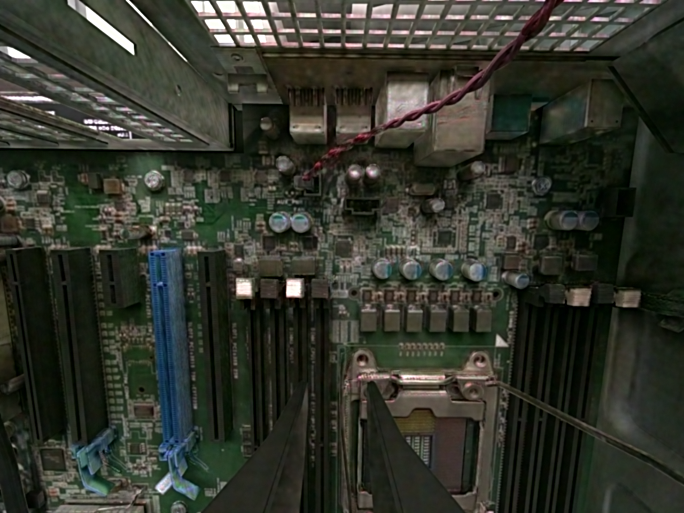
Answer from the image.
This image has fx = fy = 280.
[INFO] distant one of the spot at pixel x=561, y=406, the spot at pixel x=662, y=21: The spot at pixel x=561, y=406.
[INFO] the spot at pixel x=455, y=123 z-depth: 95 mm.
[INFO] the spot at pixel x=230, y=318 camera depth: 133 mm.
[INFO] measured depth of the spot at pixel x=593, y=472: 146 mm.
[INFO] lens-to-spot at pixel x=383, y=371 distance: 136 mm.
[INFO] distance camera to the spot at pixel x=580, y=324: 135 mm.
